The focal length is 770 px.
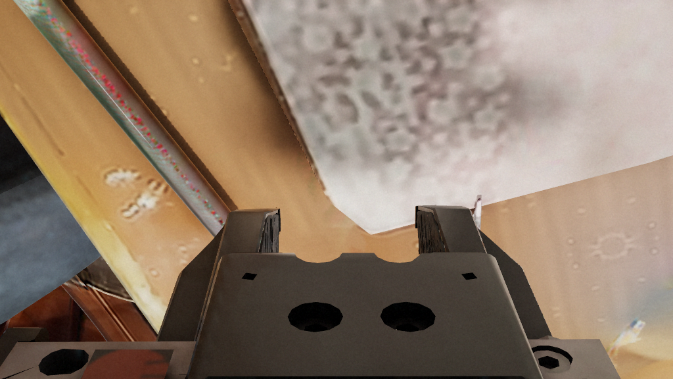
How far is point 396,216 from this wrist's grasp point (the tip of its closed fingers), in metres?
0.043

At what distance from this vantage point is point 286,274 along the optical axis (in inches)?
3.59

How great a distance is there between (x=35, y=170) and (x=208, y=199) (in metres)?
0.237

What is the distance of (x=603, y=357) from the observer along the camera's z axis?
0.094 meters

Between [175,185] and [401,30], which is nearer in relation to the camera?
[401,30]

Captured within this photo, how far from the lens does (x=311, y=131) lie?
204mm

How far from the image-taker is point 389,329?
8.0cm

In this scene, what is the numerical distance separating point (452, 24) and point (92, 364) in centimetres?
12.3

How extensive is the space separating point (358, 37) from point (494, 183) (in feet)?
0.191

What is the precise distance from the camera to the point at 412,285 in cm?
8.9

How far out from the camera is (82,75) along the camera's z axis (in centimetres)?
18.8

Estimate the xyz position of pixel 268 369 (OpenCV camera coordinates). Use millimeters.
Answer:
(-7, 17, 74)

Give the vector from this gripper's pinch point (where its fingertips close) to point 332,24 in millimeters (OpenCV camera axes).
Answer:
(-2, -49, 2)

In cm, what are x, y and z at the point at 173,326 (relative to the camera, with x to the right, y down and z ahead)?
(-2.6, 2.2, 12.3)

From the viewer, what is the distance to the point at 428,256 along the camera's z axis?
0.313 feet

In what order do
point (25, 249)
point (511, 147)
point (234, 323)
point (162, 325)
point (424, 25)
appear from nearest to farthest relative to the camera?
1. point (234, 323)
2. point (162, 325)
3. point (424, 25)
4. point (511, 147)
5. point (25, 249)

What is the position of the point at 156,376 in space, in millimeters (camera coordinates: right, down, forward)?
(-21, 21, 88)

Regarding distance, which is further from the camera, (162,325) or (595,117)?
(595,117)

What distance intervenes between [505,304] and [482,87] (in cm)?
11.5

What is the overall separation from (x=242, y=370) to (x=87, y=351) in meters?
0.031

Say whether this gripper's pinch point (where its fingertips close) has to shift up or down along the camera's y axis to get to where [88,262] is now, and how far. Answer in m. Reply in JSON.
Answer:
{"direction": "down", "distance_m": 0.034}

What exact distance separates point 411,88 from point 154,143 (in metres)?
0.068

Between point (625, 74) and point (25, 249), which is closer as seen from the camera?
point (625, 74)

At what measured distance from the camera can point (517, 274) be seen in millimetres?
137

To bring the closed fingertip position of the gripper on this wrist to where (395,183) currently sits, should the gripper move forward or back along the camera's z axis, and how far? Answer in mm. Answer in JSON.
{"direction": "forward", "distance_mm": 32}

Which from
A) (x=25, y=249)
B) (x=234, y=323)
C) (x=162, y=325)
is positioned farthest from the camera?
(x=25, y=249)

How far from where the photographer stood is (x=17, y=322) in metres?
1.378
